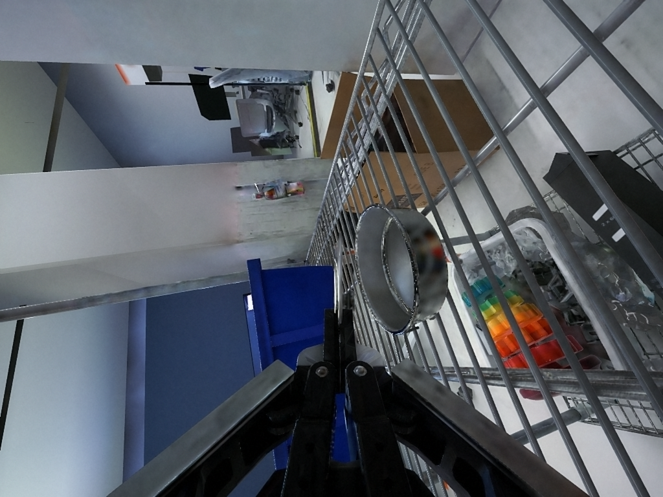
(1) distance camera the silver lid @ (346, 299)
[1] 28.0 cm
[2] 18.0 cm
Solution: [2]
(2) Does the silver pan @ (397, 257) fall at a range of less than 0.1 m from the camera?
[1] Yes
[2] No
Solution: [2]
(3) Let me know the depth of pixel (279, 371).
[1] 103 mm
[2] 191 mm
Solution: [1]
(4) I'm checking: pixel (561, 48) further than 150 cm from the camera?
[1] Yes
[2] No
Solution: [2]
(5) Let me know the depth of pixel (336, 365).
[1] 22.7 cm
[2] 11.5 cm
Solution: [2]
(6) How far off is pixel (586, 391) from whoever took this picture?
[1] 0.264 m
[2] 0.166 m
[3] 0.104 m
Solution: [3]
